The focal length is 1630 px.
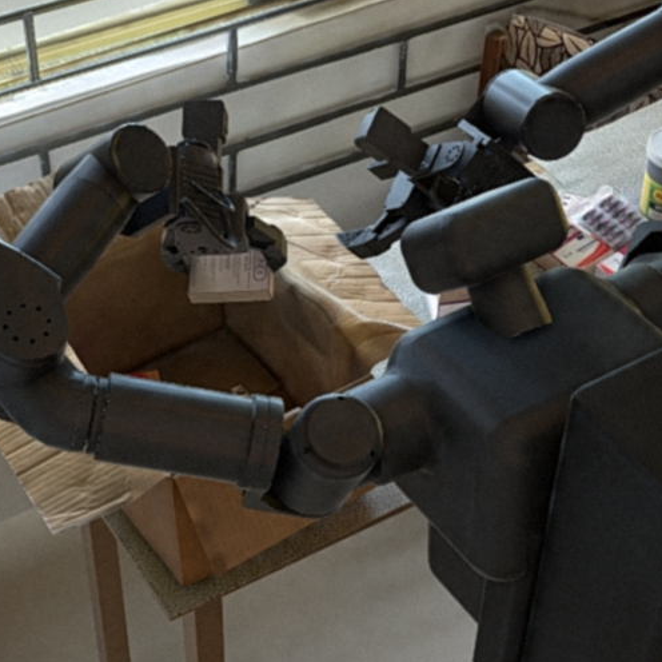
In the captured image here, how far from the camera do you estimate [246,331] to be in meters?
2.192

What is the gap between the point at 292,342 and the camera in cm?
206.7

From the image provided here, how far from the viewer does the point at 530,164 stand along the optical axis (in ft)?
8.328

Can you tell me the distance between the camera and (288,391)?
84.75 inches

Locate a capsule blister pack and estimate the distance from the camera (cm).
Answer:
[598, 211], 238.9 cm

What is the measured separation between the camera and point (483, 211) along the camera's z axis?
5.170 feet

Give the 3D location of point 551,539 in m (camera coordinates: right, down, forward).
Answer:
(0.214, 0.203, 1.567)

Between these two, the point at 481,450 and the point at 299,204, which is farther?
the point at 299,204

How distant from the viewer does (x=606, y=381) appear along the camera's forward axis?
1449 millimetres

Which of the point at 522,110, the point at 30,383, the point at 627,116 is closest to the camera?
the point at 30,383

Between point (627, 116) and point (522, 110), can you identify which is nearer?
point (522, 110)

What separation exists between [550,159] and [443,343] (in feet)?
0.950

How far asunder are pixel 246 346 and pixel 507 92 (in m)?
0.599

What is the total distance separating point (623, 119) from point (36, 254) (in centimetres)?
132.3

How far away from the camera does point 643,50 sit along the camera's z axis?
69.46 inches

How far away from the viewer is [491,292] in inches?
63.12

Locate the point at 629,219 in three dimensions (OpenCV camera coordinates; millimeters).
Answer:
(437, -164, 2381)

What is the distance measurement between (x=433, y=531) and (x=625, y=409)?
1.316 feet
